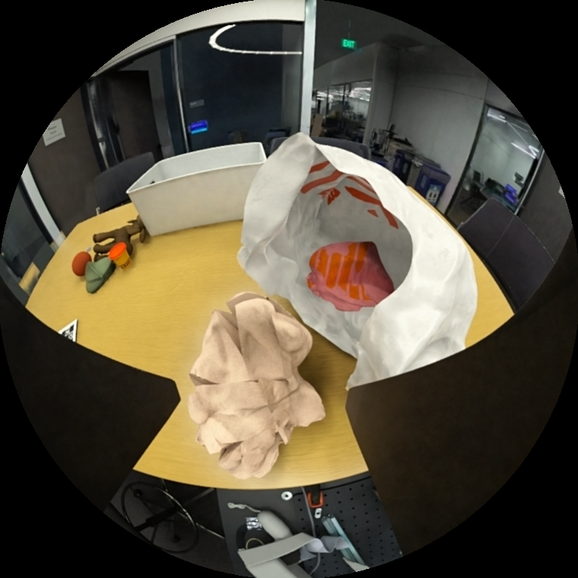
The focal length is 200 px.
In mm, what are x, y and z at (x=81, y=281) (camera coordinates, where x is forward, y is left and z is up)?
(381, 639, 22)

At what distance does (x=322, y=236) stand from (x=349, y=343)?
27.4 centimetres

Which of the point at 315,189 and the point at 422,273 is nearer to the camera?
the point at 422,273

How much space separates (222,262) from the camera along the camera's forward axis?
421 millimetres

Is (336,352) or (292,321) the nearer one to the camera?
(292,321)

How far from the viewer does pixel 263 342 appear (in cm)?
20.2

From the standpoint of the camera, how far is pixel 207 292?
37.0 cm

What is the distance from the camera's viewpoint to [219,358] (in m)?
0.20

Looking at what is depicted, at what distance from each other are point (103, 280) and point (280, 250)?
480 millimetres

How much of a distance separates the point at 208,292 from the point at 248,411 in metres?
0.25

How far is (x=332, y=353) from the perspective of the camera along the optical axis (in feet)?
0.99

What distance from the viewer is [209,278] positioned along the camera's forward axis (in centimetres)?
39.3

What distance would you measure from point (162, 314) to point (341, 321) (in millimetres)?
335

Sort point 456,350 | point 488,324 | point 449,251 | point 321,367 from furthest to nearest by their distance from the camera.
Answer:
point 488,324, point 321,367, point 456,350, point 449,251

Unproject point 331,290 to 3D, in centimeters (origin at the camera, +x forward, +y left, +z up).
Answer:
(37.0, -8.0, -0.4)

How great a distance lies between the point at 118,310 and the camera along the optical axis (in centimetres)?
33.3

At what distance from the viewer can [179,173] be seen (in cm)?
57.7
